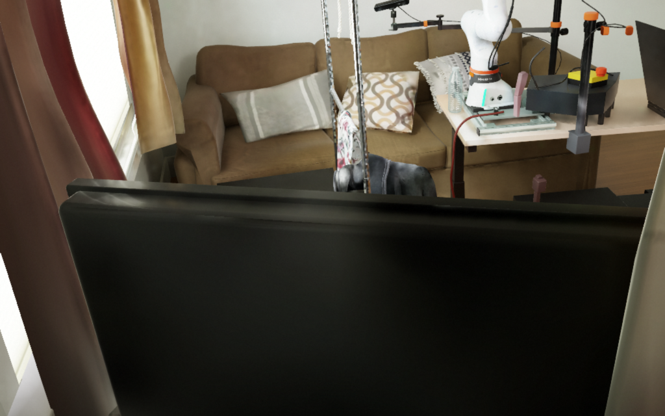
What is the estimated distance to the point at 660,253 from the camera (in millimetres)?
792

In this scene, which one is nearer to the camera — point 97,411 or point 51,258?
point 51,258

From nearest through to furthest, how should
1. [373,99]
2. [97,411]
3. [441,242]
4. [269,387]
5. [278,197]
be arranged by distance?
[441,242] < [278,197] < [269,387] < [97,411] < [373,99]

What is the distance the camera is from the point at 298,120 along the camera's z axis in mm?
3416

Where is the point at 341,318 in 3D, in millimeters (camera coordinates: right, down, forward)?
(15, 175, 964)

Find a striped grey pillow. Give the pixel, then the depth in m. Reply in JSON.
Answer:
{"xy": [284, 113], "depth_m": 3.402}

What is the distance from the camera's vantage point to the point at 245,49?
3.524 m

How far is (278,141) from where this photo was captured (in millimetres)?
3348

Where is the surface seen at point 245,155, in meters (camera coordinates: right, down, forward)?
(-0.463, -0.281, 3.210)

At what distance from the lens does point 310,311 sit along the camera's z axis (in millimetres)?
971

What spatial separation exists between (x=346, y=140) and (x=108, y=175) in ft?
3.596

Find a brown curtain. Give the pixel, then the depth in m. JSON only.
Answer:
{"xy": [161, 121], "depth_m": 2.579}

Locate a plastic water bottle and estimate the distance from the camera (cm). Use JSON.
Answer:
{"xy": [458, 89], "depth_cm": 263.1}

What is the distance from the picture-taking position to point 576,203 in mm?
2937

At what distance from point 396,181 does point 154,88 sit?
1090mm

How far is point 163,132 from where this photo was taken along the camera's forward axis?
260.3 centimetres

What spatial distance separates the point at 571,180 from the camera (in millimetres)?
3279

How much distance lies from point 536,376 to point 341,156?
5.311 ft

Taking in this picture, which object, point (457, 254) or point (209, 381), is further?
point (209, 381)

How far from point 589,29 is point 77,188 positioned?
6.163 ft
